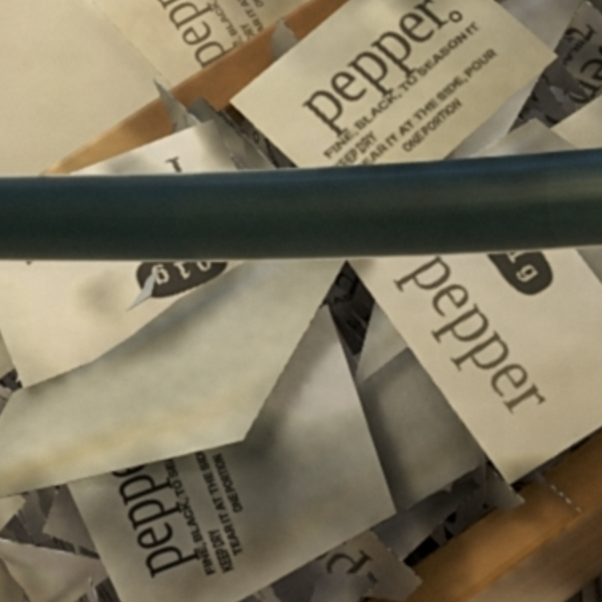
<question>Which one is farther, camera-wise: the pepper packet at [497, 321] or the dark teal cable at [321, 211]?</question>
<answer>pepper packet</answer>
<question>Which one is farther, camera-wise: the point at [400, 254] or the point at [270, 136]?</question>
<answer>point at [270, 136]</answer>
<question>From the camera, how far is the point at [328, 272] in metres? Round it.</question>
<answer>0.33</answer>
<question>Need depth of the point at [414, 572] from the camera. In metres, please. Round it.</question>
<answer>0.32</answer>
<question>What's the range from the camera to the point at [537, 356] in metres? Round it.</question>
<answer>0.33</answer>
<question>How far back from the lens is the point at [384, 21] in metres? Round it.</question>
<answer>0.35</answer>
